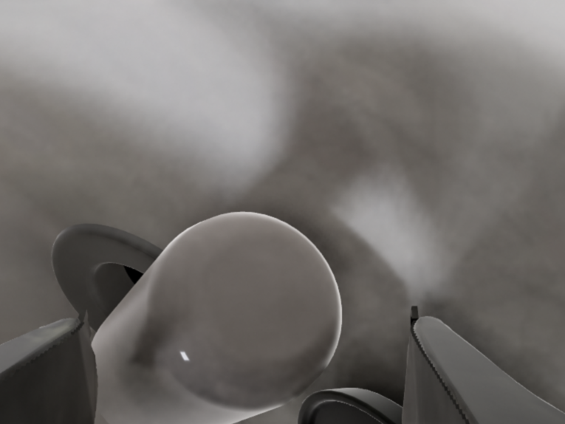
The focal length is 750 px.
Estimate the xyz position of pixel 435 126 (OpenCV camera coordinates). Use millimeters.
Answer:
(15, -8, 72)

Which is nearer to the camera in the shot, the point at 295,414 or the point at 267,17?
the point at 267,17

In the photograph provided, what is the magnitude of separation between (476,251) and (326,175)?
0.87 inches

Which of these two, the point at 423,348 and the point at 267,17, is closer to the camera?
the point at 267,17

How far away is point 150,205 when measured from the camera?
137 mm

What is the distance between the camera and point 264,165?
107 mm

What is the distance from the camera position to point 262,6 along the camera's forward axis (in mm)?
69

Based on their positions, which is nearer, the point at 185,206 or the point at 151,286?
the point at 151,286

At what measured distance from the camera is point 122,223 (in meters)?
0.147

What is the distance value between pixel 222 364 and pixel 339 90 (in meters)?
0.039

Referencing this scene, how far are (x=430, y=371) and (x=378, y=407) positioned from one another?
41 millimetres

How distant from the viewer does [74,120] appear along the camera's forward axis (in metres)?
0.124

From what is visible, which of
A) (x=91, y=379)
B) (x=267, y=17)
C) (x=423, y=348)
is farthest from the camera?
(x=91, y=379)

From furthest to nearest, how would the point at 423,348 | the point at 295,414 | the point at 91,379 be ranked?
the point at 295,414 > the point at 91,379 > the point at 423,348

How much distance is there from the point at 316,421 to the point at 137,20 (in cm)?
8.9

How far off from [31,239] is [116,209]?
0.035 meters

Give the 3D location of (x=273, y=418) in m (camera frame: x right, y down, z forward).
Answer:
(-0.002, 0.047, 0.169)

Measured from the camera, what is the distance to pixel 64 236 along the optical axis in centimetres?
15.8

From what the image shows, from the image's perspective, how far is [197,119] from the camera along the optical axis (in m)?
0.106

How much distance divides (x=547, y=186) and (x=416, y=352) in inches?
1.36

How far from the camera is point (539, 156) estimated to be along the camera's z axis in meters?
0.062

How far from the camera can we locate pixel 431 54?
5.7 cm

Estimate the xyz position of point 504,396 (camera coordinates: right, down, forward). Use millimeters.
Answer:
(22, 18, 73)
